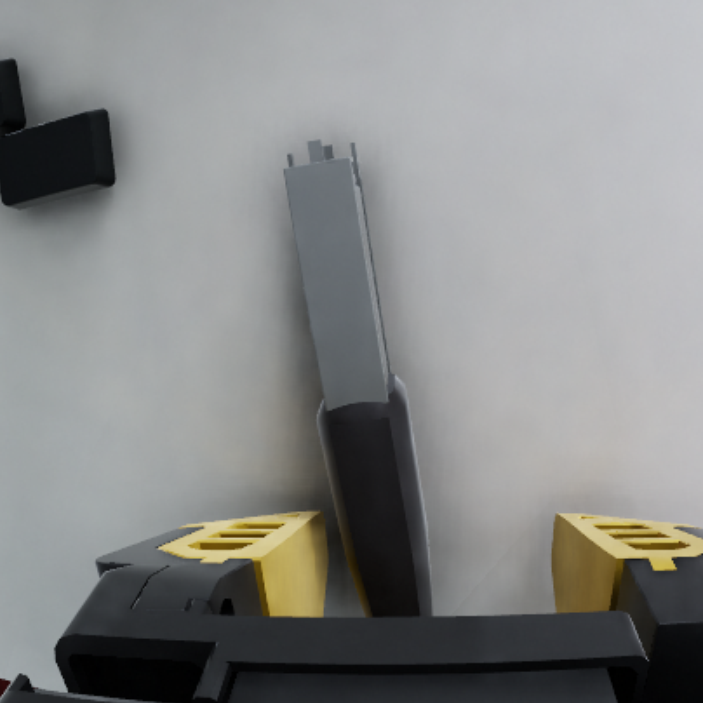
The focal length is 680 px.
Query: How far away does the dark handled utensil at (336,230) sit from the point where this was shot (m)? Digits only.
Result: 0.120
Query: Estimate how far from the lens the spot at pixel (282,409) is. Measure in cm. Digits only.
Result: 15.3
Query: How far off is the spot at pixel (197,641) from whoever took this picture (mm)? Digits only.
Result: 70
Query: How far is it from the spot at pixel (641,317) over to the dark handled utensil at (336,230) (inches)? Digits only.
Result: 2.8
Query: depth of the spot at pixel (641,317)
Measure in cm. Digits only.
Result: 14.1
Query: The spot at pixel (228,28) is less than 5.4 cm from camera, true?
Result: No
